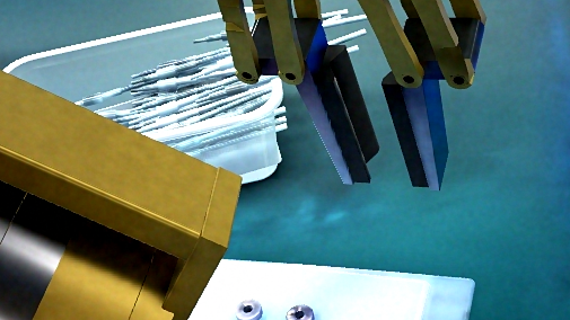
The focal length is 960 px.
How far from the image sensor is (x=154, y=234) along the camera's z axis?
0.213 meters

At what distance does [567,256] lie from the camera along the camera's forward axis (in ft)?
1.652

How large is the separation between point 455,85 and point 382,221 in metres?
0.218

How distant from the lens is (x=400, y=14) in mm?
719

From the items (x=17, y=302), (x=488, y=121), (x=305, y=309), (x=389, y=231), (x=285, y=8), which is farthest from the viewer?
(x=488, y=121)

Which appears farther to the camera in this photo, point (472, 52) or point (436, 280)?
point (436, 280)

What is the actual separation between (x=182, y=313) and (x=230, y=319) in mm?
293

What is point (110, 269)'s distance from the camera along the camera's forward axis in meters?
0.221

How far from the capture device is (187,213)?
0.217m

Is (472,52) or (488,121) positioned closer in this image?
(472,52)

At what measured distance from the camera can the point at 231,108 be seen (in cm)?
62.1

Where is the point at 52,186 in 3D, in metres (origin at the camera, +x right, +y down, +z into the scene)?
(-0.051, 0.006, 0.208)

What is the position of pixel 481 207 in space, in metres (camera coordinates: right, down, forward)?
(0.112, 0.027, 0.544)

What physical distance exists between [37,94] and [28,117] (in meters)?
0.011

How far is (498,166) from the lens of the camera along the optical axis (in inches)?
22.36

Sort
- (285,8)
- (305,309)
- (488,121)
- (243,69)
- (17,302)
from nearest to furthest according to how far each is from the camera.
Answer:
(17,302) < (285,8) < (243,69) < (305,309) < (488,121)

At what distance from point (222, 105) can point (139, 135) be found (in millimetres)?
379

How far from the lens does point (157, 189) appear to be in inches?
8.60

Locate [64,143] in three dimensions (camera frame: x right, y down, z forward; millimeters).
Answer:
(-50, -4, 216)

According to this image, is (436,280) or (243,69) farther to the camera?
(436,280)

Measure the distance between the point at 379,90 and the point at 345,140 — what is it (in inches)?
10.07

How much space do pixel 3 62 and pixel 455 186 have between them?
413 millimetres

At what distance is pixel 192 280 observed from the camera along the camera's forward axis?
217 millimetres
